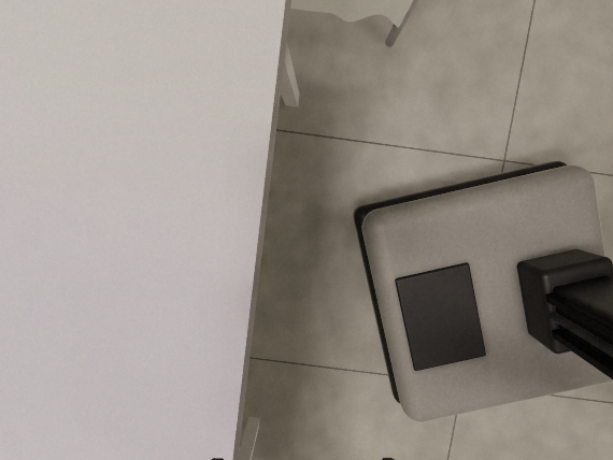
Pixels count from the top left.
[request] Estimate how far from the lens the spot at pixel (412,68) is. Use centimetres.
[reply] It's 82.9 cm away.
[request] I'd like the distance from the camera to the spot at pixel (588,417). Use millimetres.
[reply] 952 mm.
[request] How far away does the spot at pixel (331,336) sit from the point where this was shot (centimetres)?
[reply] 94.3 cm, roughly.
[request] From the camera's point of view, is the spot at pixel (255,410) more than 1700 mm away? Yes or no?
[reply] no
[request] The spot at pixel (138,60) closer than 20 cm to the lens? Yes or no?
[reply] yes
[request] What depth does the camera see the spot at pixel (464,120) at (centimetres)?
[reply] It's 84.4 cm away.
